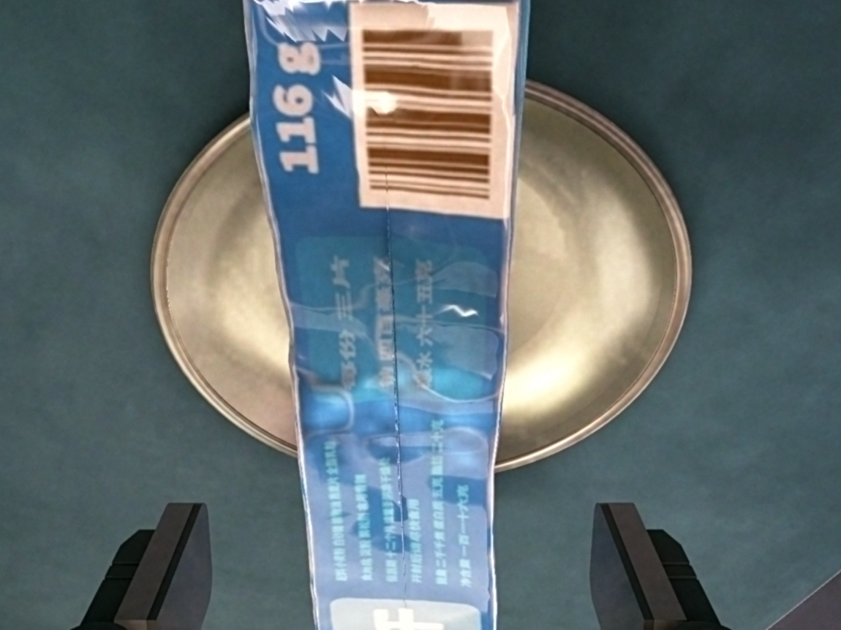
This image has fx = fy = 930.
> Must the jaws be moved left so they line up with the point at column 553, row 421? Answer yes or no.
no
> Must the jaws be moved left so they line up with the point at column 161, row 211? Answer yes or no.
yes
> Must the jaws be moved left so they line up with the point at column 219, row 95? Answer yes or no.
yes
> Using the camera on the wrist, should the hand be nudged up or down to point right at the point at column 161, row 211?
up
